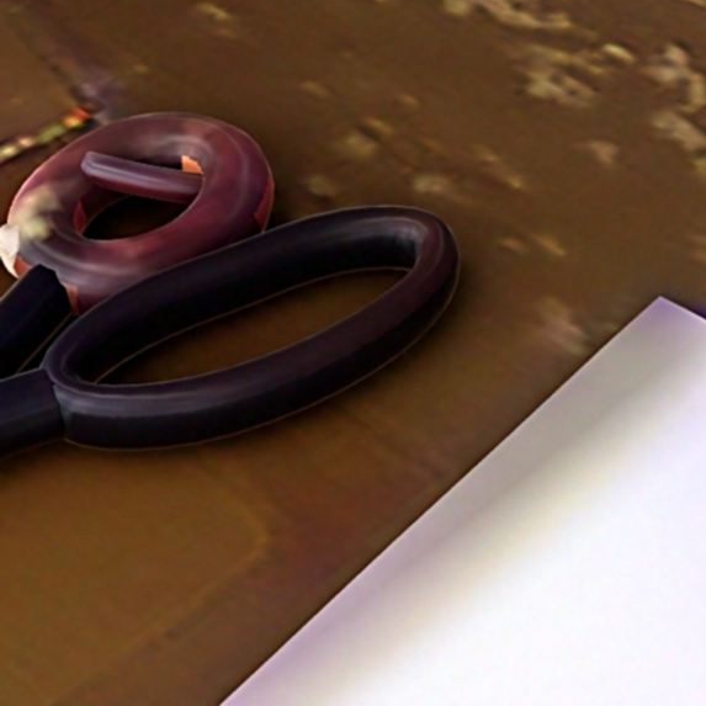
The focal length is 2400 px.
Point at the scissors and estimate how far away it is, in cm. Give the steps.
Location: (227, 207)
Edges: (8, 290), (459, 262)
Size in pixels = √((459 − 8)² + (290 − 262)²) = 452 px
Actual size ≈ 9.3 cm
Distance = focal length × actual size / size in pixels = 2400 × 9.3 / 452 = 49.4 cm
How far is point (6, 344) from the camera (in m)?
0.482
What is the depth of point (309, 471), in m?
0.474
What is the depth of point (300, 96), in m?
0.563
